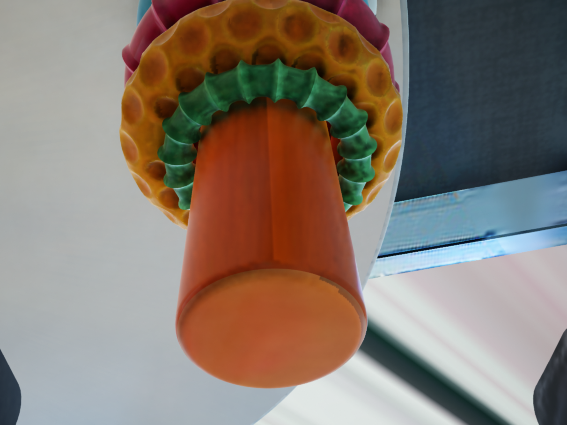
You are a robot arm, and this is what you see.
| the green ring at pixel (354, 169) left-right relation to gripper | Right. |
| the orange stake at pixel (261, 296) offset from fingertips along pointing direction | 0.006 m. |
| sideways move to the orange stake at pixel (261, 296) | Left: 0.002 m. |
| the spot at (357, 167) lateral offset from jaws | Right: 0.025 m. |
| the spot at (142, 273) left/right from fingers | Left: 0.086 m. |
